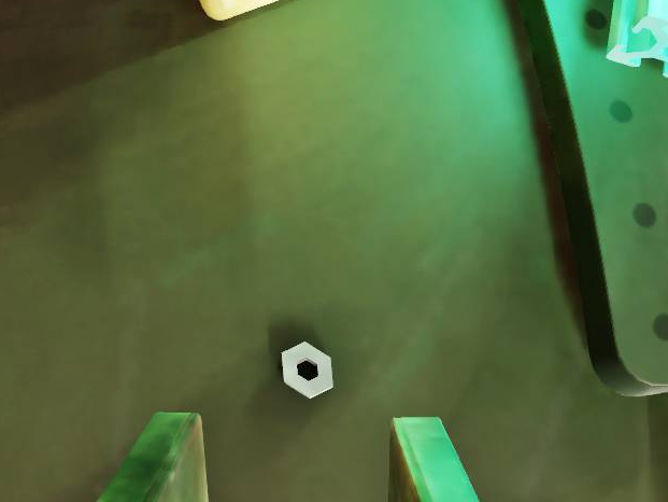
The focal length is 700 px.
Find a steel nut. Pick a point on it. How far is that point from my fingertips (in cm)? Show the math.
Where the fingertips would meet: at (296, 477), depth ~ 10.4 cm
Steel nut: at (304, 387), depth ~ 14.6 cm
Forward = object depth - fingertip depth = 14.6 - 10.4 = 4.2 cm
Right of the fingertips ~ 0.0 cm
Down from the fingertips ~ -1.0 cm
Straight-line distance = sqrt(forward**2 + right**2 + down**2) = sqrt(4.2**2 + 0.0**2 + (-1.0)**2) = 4.3 cm
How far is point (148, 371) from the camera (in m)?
0.15
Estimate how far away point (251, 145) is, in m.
0.16
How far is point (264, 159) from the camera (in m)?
0.16
